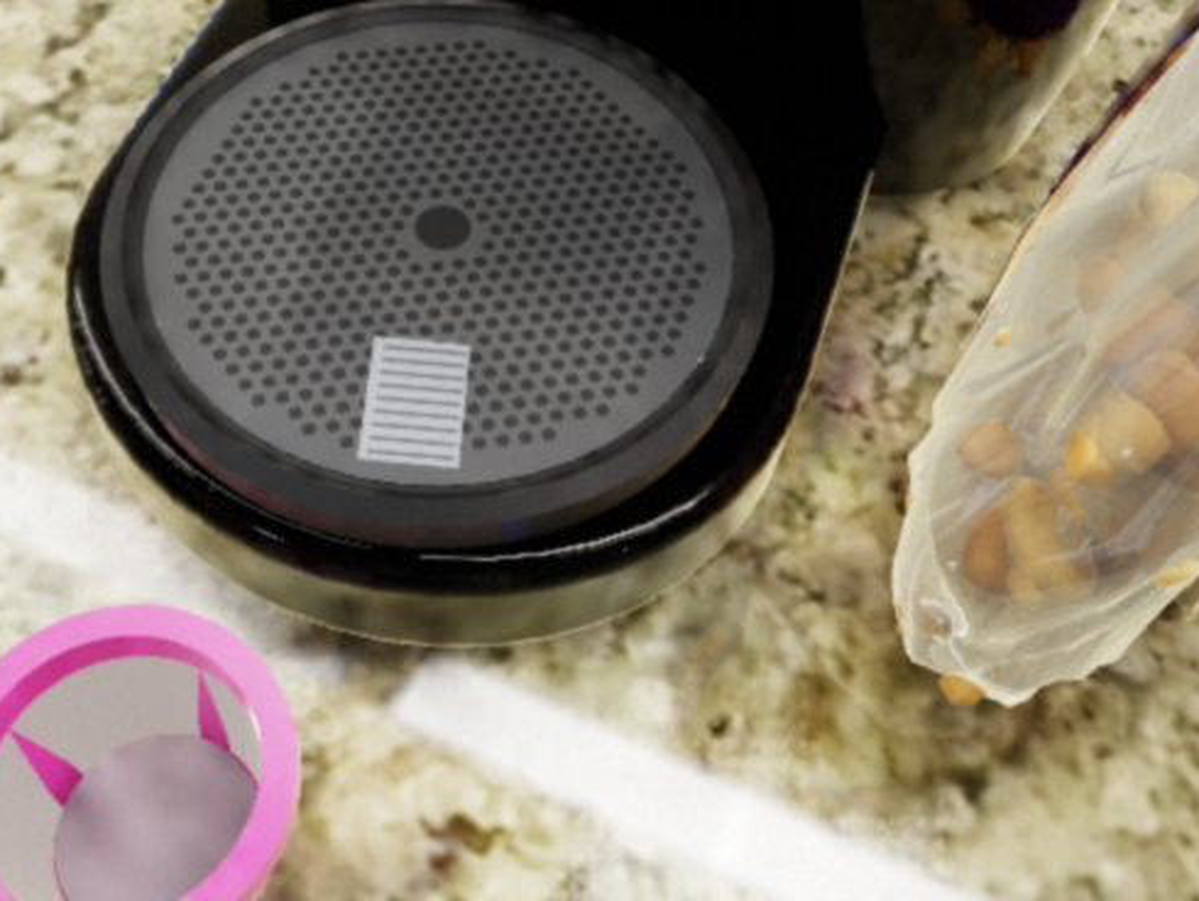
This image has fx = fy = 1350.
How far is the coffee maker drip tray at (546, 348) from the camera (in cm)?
23.9
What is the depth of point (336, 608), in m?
0.23
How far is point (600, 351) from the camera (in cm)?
23.4
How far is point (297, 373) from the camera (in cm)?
22.8
